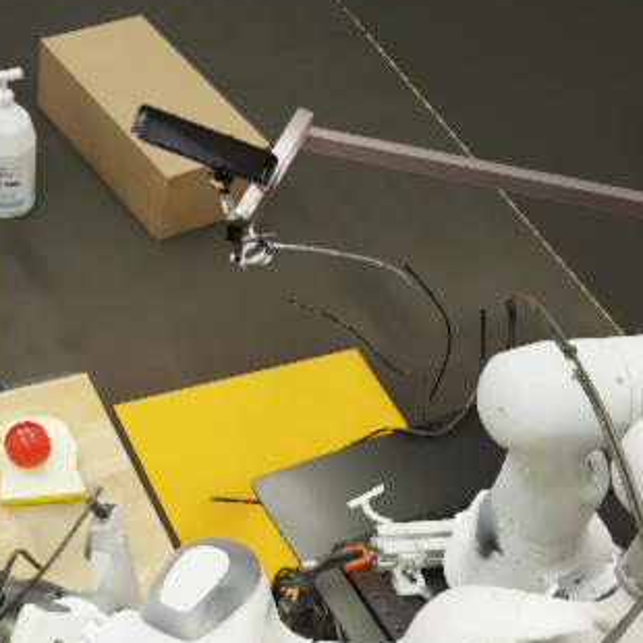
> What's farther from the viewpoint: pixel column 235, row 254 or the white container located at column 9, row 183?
the white container located at column 9, row 183
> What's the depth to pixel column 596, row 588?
approx. 1.52 m
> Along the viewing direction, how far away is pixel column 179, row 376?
approx. 2.72 m
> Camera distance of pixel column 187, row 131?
approx. 1.38 m
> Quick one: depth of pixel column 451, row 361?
approx. 2.92 m
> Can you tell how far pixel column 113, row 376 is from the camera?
approx. 2.69 m
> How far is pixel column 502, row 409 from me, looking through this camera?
approx. 1.23 m
